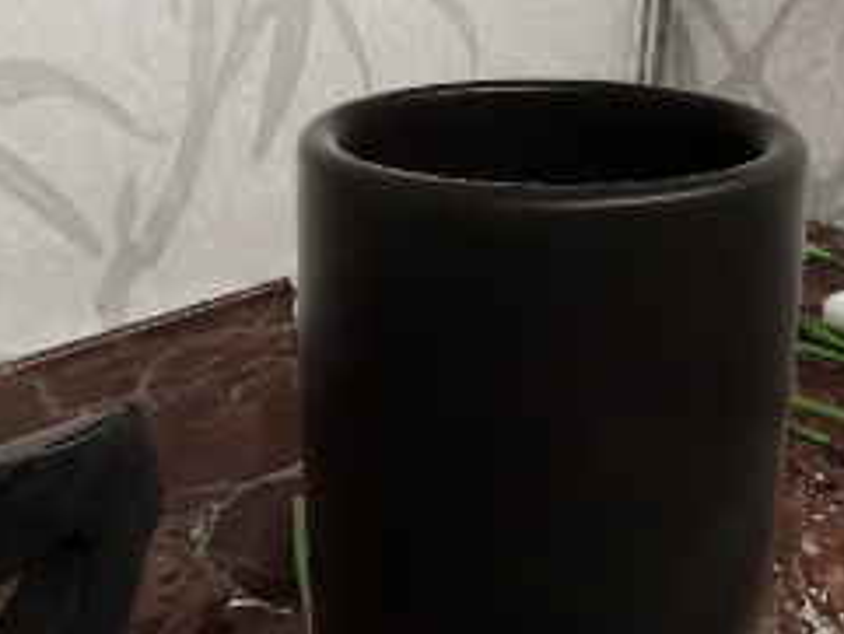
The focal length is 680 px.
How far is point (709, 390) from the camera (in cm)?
7.6
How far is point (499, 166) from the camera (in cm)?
13.0
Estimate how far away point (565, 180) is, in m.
0.131
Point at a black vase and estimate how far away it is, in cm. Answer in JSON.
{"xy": [464, 520], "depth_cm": 8.0}
